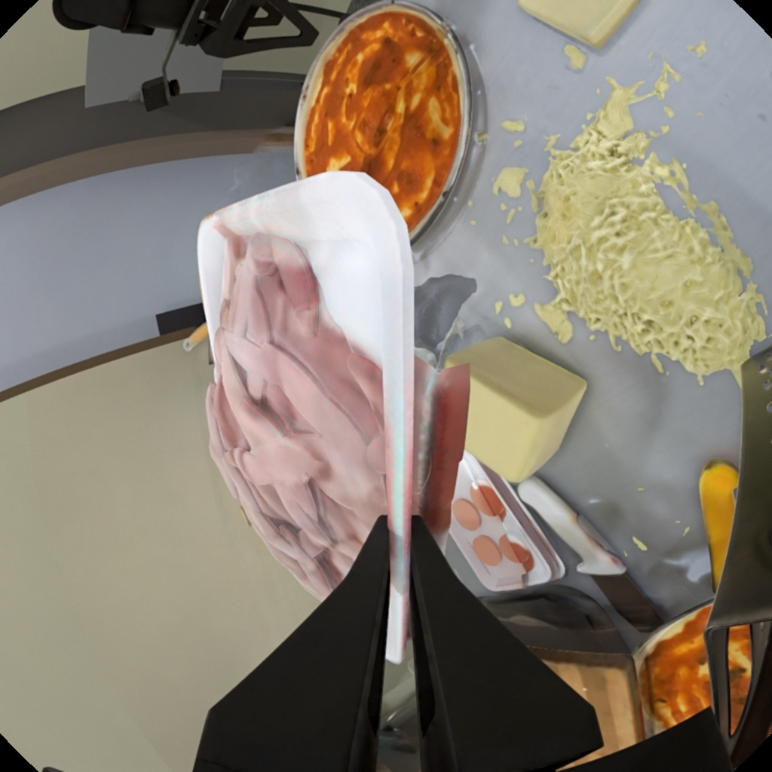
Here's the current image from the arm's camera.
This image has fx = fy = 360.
lateral delta fingertips to the white handled knife @ (576,525)
(in centimeters) Round it. Spell it out.
Answer: right seventeen centimetres
Left/right offset of the pale yellow cheese block @ (525,389) with respect to the end effector? (in centimeters) Round it. Spell it out.
Answer: right nine centimetres
How far ahead along the tool axis is the white handled knife @ (576,525) from the TCP? (in centimeters) Round it. Spell it out.
Answer: fourteen centimetres
